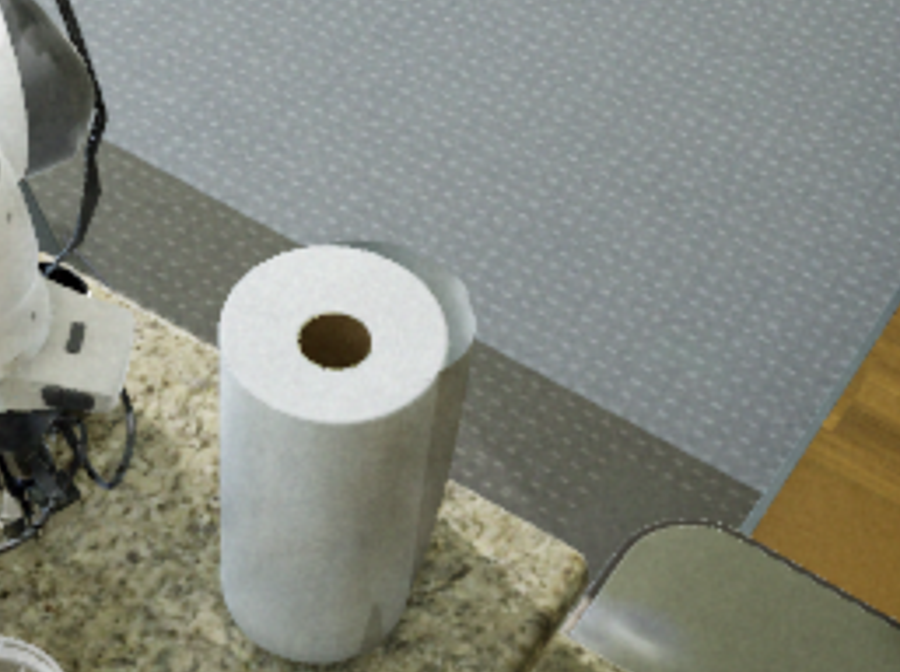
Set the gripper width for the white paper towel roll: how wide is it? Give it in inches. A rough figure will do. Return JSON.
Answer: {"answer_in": 6}
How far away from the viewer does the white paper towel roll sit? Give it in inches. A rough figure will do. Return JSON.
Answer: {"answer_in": 47}
